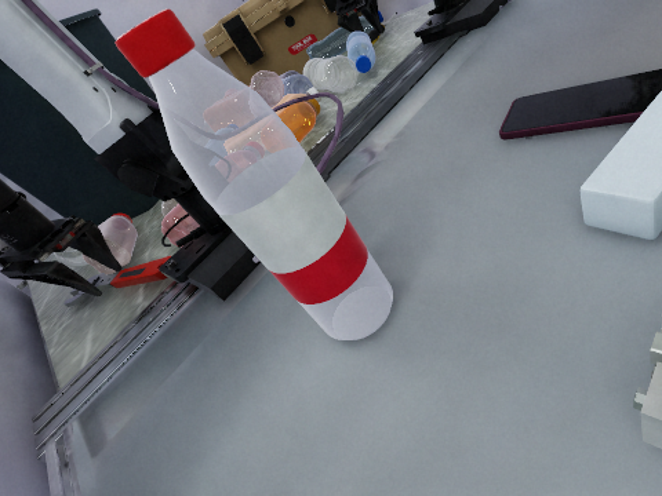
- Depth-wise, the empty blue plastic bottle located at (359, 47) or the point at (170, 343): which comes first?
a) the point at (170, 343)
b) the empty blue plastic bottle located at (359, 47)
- a
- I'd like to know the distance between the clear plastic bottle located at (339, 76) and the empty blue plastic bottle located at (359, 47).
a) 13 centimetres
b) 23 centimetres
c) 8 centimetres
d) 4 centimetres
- c
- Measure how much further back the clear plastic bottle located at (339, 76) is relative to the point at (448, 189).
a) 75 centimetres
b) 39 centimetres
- b
